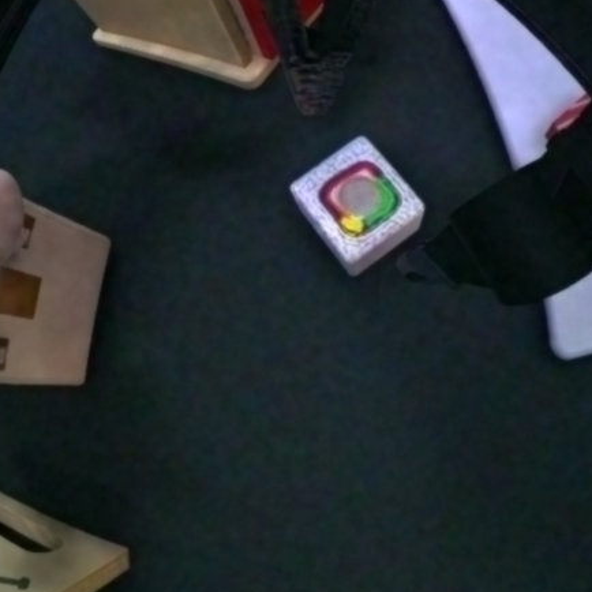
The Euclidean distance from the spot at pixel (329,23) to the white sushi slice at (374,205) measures 7 cm.
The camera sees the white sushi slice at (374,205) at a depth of 13 cm.
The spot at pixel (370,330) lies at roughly 15 cm from the camera.
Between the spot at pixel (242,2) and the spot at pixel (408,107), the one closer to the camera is the spot at pixel (242,2).
